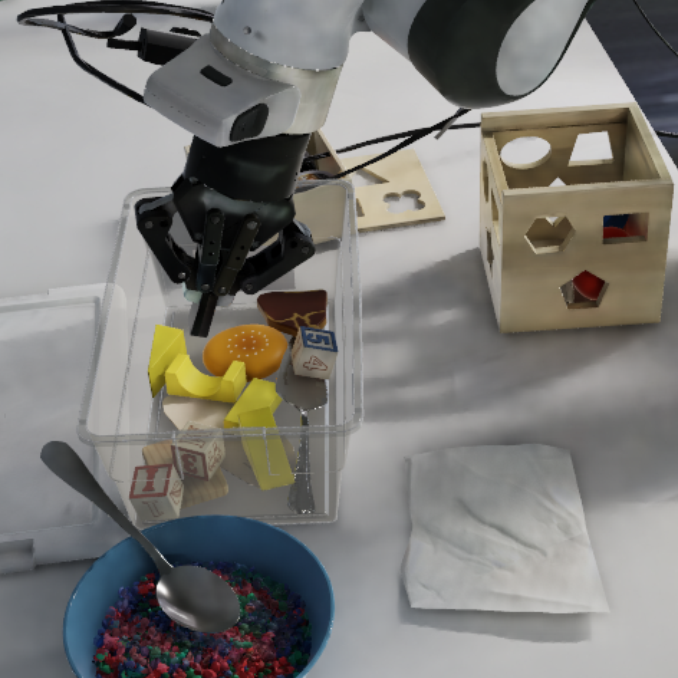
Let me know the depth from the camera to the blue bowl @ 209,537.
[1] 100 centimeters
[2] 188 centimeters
[1] 100 centimeters
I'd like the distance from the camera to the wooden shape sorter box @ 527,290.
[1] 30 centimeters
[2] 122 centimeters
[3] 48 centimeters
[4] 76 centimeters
[2] 122 centimeters
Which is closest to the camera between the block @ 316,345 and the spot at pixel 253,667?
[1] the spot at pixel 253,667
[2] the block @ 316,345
[1] the spot at pixel 253,667
